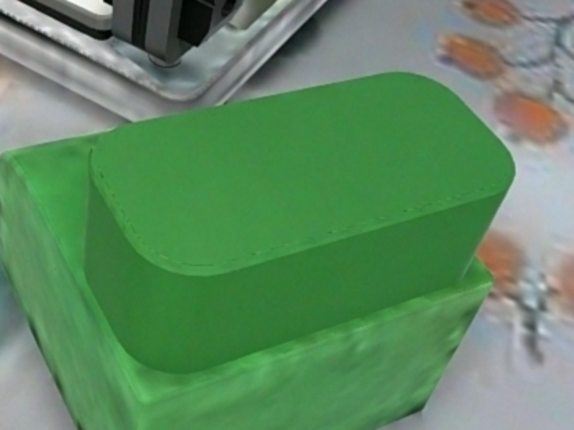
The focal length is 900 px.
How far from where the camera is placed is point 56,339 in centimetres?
14.7

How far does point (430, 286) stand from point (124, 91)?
3.91 inches

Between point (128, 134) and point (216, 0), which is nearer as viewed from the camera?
point (128, 134)

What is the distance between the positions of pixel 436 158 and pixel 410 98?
0.044ft

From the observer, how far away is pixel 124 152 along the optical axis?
0.383ft

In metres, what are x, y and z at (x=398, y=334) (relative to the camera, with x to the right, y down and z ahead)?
(0.017, 0.018, 0.139)

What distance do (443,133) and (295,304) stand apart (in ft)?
0.114

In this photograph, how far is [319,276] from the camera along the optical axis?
11.8cm

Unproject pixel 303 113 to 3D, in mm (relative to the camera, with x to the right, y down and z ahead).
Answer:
(2, -14, 130)

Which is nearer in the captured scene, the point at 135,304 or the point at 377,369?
the point at 135,304

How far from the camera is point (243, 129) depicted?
125 mm

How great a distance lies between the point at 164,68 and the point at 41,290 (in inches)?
2.99

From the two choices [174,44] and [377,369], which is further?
[174,44]

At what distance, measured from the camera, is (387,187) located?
12.2 cm

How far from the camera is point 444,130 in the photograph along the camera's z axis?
13.4cm

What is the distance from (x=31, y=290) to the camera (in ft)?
0.505

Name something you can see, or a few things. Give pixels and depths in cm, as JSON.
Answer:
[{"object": "green toy block", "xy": [288, 223], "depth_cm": 11.3}]

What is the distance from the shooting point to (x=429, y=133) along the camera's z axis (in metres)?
0.132
